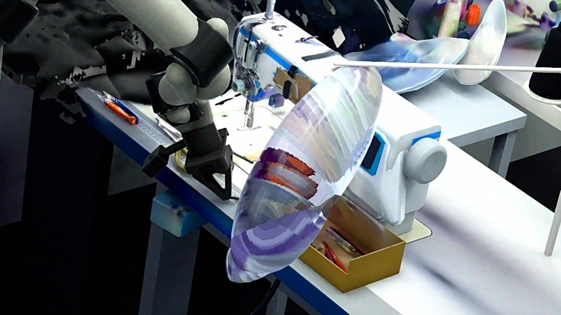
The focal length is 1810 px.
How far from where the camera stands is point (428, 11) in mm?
3778

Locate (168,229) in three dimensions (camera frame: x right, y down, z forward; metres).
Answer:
(-0.191, 0.123, 3.075)

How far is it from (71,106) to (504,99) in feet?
5.705

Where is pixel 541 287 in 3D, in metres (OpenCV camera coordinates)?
(0.422, 0.211, 2.922)

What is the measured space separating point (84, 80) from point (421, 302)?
81.5 centimetres

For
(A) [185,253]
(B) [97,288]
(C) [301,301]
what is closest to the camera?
(C) [301,301]

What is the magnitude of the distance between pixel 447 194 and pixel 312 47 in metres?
0.354

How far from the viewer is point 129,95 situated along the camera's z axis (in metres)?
3.245

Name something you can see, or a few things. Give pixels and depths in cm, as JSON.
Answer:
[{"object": "white sewing machine", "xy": [421, 169], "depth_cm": 284.6}]

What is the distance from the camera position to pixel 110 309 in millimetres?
3975

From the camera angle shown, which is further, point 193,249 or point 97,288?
point 97,288

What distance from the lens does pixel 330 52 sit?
3.040 m

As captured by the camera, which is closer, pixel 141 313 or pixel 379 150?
pixel 379 150

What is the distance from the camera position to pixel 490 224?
3.068m

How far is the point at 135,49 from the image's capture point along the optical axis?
3336mm

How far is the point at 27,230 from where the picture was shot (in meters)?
3.721

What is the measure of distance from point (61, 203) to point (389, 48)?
0.720 meters

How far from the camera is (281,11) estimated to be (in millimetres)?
3508
